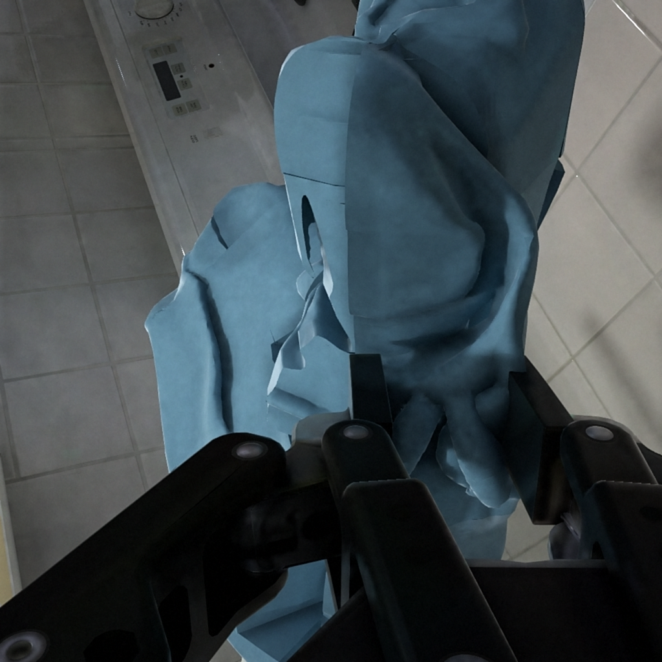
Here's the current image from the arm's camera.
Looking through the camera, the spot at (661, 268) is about 52 centimeters away.
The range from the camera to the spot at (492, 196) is 14 centimeters.
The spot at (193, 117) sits 84 centimeters from the camera.
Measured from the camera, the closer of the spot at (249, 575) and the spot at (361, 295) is the spot at (249, 575).
